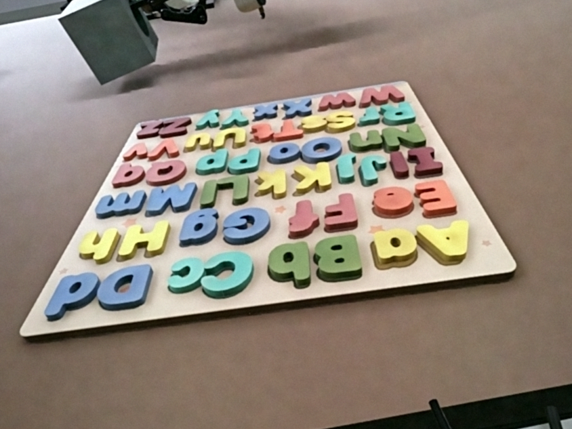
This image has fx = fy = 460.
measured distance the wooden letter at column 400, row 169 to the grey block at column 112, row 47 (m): 0.43
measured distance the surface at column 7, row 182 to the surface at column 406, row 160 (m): 0.39
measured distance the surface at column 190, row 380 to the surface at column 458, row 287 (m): 0.16
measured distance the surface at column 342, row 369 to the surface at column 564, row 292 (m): 0.13
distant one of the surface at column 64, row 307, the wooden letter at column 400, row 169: wooden letter at column 400, row 169
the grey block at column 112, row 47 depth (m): 0.59
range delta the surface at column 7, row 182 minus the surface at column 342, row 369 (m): 0.24
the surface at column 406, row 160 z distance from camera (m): 0.36
